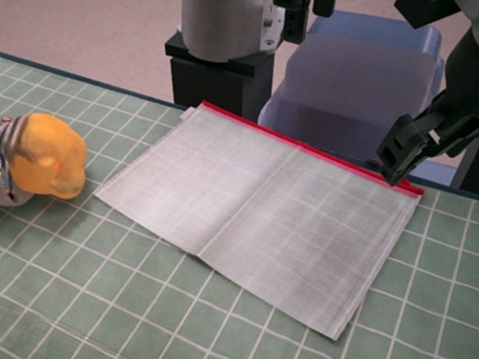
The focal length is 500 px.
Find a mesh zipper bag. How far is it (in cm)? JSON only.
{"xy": [266, 220], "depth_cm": 59.9}
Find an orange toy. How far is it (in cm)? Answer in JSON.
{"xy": [55, 150], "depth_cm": 56.9}
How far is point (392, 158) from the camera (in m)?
0.404
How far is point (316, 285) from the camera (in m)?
0.533
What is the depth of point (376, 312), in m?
0.511
